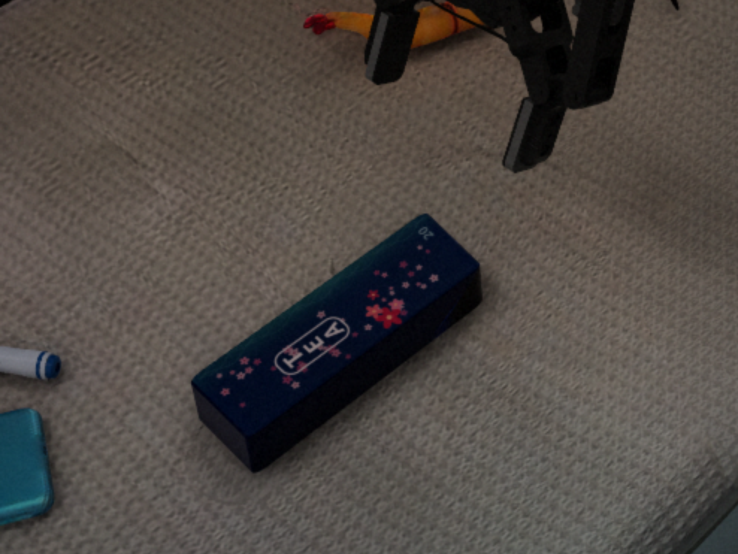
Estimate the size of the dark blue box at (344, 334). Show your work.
Real size ≈ 17.3 cm
Edge pixels: (213, 434), (461, 245)
Size in the image = √((461 - 213)² + (434 - 245)²) = 312 px
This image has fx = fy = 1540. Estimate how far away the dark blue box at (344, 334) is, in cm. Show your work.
Depth = focal length × real size / size in the image = 1540 × 17.3 / 312 = 85.4 cm
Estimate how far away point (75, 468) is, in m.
0.80
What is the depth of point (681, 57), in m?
1.02
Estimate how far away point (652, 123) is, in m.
0.98
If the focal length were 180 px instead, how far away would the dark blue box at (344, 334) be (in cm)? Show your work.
Depth = focal length × real size / size in the image = 180 × 17.3 / 312 = 10.0 cm
